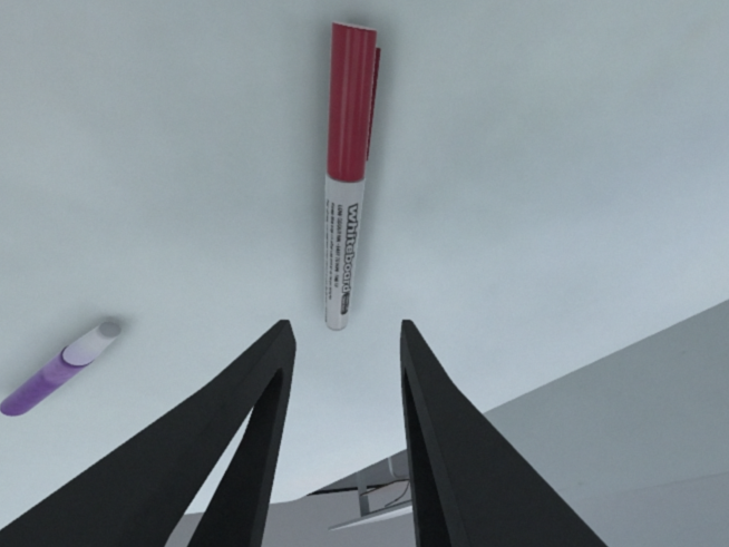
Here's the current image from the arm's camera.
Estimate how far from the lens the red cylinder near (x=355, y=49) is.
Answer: About 84 mm
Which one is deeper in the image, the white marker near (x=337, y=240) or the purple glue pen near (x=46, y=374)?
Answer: The purple glue pen
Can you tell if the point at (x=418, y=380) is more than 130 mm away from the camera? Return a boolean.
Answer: False
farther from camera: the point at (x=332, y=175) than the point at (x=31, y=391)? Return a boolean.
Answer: False
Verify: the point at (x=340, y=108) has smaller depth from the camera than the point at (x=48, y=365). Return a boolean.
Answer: True
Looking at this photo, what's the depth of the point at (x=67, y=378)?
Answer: About 175 mm
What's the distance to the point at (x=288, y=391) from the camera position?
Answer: About 88 mm
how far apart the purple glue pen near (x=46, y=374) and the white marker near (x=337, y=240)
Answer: About 198 mm
